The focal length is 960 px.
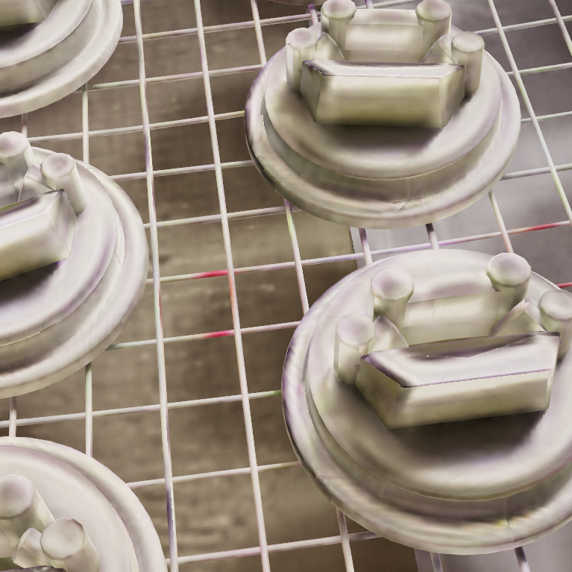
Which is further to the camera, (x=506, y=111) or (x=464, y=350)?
(x=506, y=111)

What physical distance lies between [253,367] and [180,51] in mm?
135

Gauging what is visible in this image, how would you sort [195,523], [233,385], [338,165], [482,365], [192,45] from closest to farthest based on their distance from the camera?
[482,365] < [338,165] < [195,523] < [233,385] < [192,45]

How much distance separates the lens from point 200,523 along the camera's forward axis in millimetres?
239

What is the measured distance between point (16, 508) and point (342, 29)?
0.131 metres

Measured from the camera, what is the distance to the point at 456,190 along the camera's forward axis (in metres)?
0.221

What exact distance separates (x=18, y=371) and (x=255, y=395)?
49 mm

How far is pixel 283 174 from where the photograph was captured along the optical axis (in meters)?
0.226

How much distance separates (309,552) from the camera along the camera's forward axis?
0.233 metres

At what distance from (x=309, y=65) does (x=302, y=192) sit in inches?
1.14

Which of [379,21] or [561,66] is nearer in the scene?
[379,21]

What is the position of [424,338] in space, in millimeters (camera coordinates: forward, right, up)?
(189, 27, -10)

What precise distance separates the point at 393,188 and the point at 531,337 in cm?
5.5

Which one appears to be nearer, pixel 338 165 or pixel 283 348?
pixel 338 165

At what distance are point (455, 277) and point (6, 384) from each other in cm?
9.2

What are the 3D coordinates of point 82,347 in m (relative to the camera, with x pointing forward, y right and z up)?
(0.200, -0.043, -0.013)

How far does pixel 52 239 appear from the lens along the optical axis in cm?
19.7

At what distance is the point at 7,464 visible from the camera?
0.176 metres

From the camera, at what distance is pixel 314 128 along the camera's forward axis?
22.4 cm

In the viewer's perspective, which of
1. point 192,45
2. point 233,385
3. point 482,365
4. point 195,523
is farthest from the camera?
point 192,45

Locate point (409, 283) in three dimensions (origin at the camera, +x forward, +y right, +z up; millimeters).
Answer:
(178, 23, 1)

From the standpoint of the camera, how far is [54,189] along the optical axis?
0.203 meters

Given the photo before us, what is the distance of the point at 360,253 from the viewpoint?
8.65 inches
